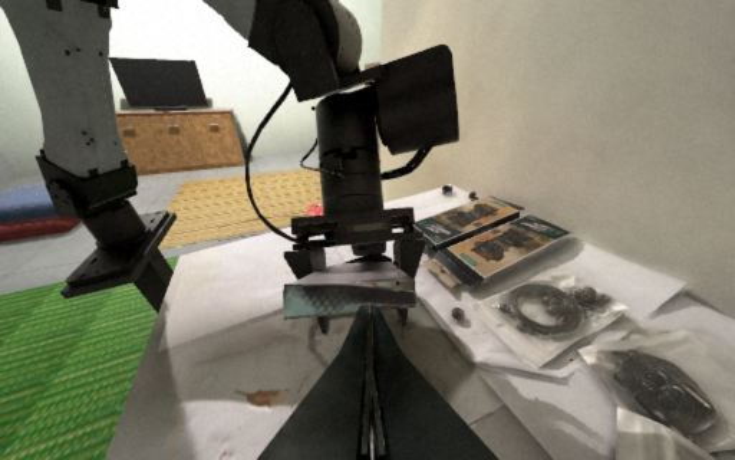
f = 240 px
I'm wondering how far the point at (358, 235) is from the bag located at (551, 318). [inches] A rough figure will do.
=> 9 inches.
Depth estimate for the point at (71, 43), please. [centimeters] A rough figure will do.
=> 23 centimeters.
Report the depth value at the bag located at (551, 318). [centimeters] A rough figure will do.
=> 25 centimeters.
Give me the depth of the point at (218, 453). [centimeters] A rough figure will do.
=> 18 centimeters.
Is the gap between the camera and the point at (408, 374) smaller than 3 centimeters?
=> Nope.
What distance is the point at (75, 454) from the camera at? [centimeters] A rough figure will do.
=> 69 centimeters.
